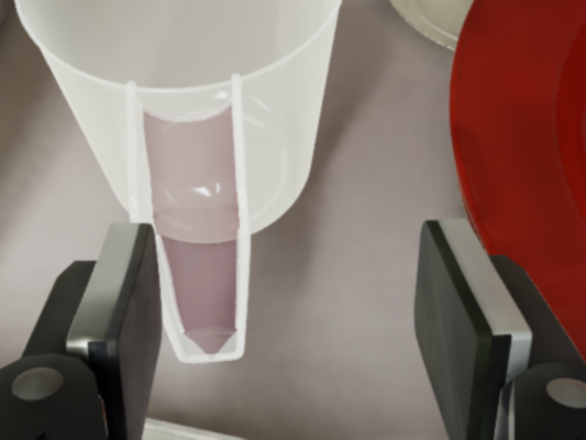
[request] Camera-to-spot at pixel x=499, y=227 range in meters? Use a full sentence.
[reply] Looking through the camera, the spot at pixel x=499, y=227 is about 0.219 m away.
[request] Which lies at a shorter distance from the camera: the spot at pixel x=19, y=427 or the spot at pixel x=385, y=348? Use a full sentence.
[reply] Of the spot at pixel x=19, y=427 and the spot at pixel x=385, y=348, nearest the camera position is the spot at pixel x=19, y=427.
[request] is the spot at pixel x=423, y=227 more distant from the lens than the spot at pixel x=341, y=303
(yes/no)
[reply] no
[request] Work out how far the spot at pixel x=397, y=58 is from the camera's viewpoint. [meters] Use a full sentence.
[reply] Along the camera's viewing axis, the spot at pixel x=397, y=58 is 0.294 m out.
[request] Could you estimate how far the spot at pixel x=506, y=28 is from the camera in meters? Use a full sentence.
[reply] The z-distance from the camera to the spot at pixel x=506, y=28 is 0.260 m.
